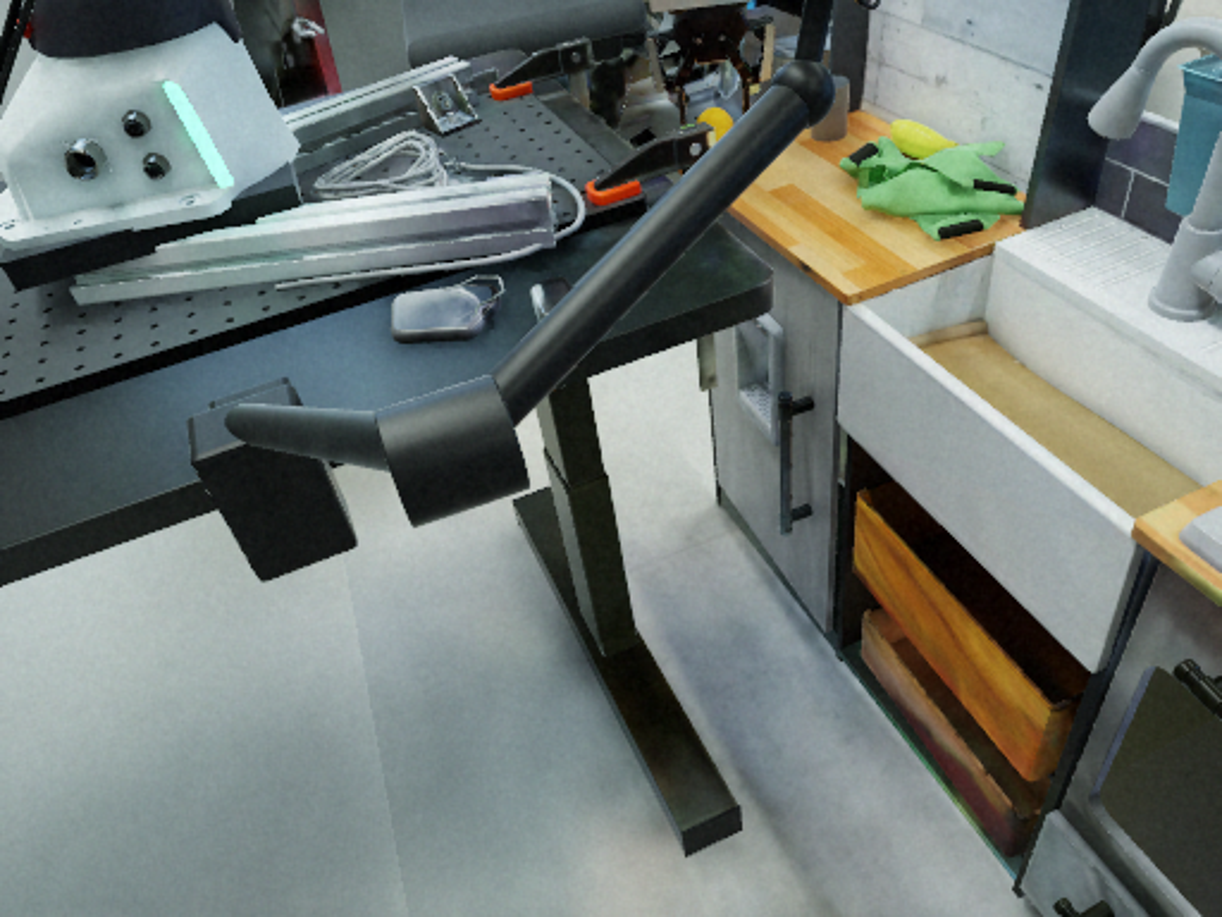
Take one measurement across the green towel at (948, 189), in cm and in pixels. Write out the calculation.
Real span ≈ 15.7 cm
Edges: (856, 186), (1018, 193)
Span in the image = sqrt((1018 - 856)^2 + (193 - 186)^2) = 162 px
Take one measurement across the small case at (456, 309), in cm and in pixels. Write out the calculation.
Real span ≈ 7.5 cm
Edges: (391, 314), (500, 307)
Span in the image = sqrt((500 - 391)^2 + (314 - 307)^2) = 109 px
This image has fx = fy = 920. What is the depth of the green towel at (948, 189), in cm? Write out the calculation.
Depth = focal length * real span / span in the image = 920 * 15.7 / 162 = 89.2 cm
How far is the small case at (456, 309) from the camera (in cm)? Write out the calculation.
Depth = focal length * real span / span in the image = 920 * 7.5 / 109 = 63.3 cm
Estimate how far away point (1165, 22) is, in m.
1.432
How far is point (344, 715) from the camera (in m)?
1.256
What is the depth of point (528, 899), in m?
1.038
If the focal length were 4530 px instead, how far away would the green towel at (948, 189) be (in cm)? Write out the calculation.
Depth = focal length * real span / span in the image = 4530 * 15.7 / 162 = 439.0 cm
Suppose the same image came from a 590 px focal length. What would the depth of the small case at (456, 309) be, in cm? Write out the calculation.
Depth = focal length * real span / span in the image = 590 * 7.5 / 109 = 40.6 cm
